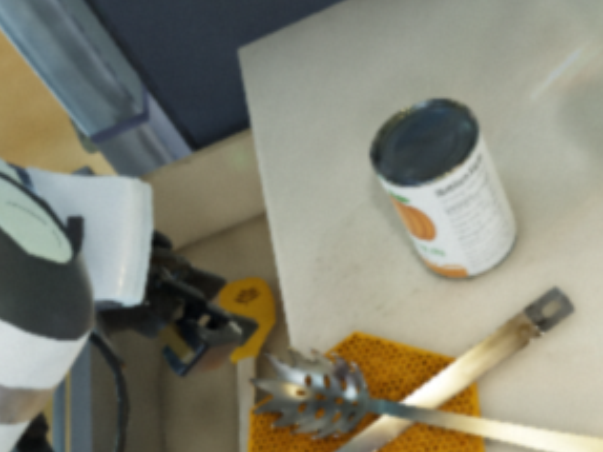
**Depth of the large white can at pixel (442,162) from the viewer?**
About 67.4 cm.

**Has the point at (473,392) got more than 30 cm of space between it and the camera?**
Yes.

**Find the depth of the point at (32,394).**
About 41.3 cm.

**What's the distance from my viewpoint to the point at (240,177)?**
About 110.5 cm.

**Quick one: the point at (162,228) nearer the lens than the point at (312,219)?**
No.

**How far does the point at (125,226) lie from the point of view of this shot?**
About 50.0 cm.

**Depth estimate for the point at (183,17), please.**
About 99.9 cm.

